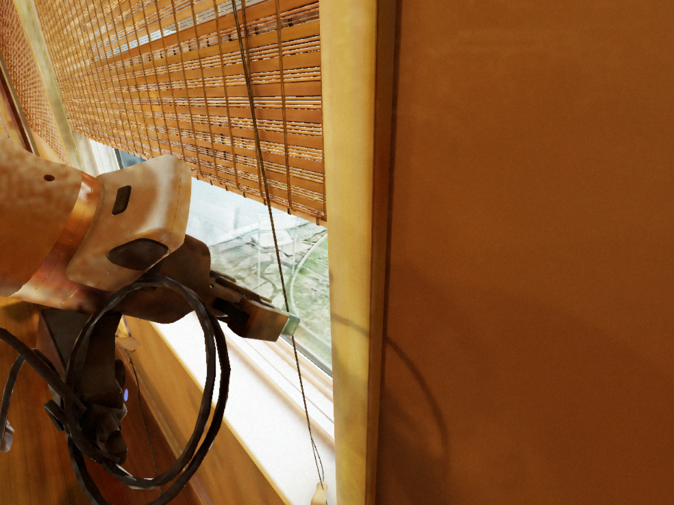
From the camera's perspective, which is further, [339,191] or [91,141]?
[91,141]

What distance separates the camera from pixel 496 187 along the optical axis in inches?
6.66

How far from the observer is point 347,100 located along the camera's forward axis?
20.0 centimetres

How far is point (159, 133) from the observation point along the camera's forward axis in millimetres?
537

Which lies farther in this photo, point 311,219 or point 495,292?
point 311,219

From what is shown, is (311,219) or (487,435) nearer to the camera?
(487,435)

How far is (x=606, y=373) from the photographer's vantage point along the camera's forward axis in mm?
158

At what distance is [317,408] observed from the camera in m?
0.56

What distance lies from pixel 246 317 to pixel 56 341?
0.422ft

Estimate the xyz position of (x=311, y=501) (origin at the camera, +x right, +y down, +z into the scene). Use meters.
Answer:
(-0.031, 0.308, 0.432)

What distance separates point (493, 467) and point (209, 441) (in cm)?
18.2

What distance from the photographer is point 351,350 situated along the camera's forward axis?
27.6 centimetres

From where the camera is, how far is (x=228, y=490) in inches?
38.05

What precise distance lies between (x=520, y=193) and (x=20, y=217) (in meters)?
0.25

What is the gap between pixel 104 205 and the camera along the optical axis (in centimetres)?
21.3

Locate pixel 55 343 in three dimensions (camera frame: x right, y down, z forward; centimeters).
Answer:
(-19.4, 6.3, 24.2)

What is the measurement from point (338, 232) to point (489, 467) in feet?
0.61
